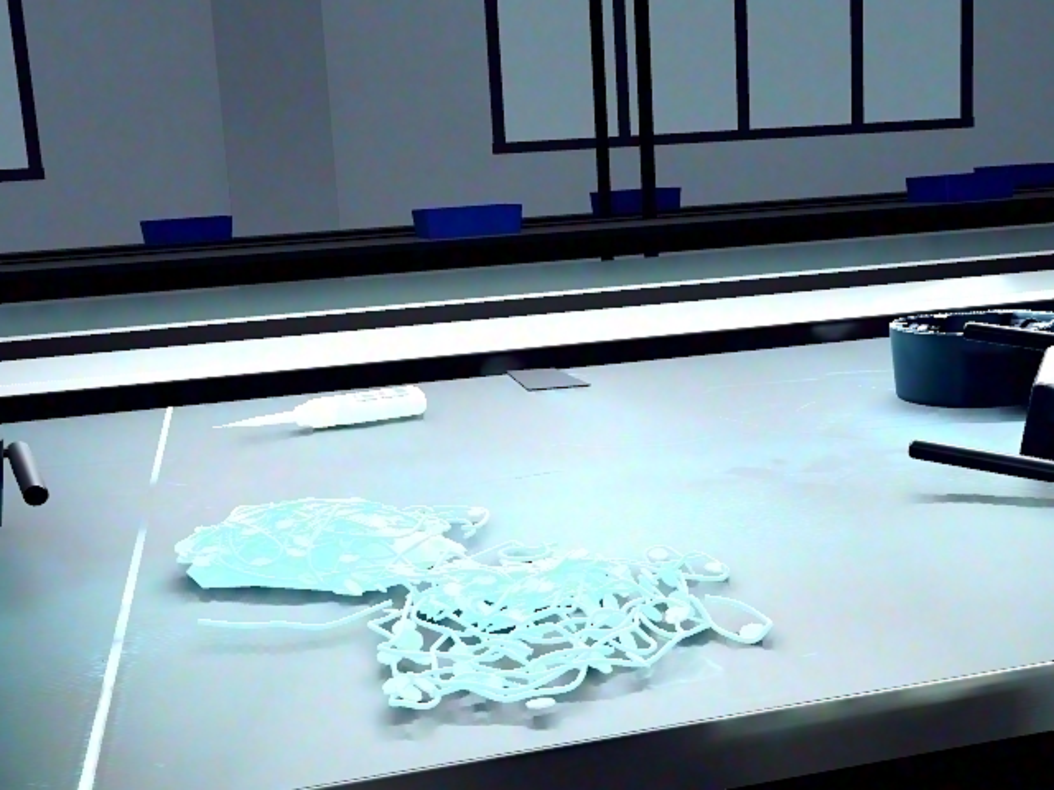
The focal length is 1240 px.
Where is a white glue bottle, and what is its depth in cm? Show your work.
Position in the image: (377, 400)
Edges: (300, 415), (424, 398)
Size in pixels = √((424 - 300)² + (415 - 398)²) = 125 px
Physical size ≈ 10.5 cm
Depth = focal length · physical size / size in pixels = 1240 · 10.5 / 125 = 104.2 cm
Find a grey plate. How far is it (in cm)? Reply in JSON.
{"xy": [537, 376], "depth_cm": 120.0}
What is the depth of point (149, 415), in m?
1.13
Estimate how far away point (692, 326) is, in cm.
132.4
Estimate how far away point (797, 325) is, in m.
1.31
